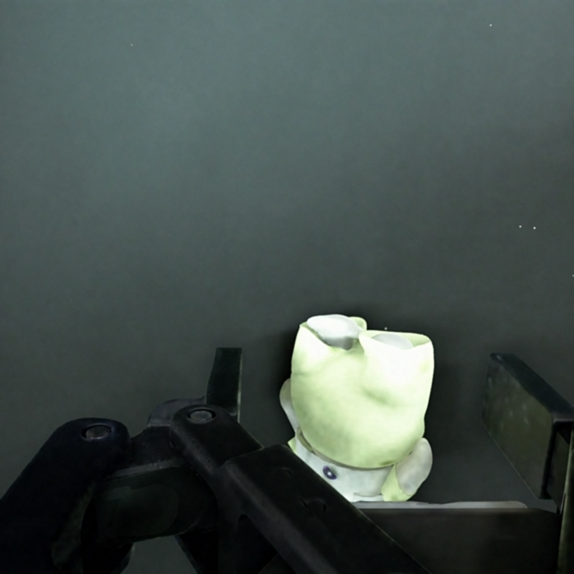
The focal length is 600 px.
| the point at column 348, row 450 z-depth | 16 cm. |
| distance the point at column 5, row 20 to the point at column 502, row 222 | 15 cm. |
| sensor-to-point at column 442, row 487 distance | 20 cm. |
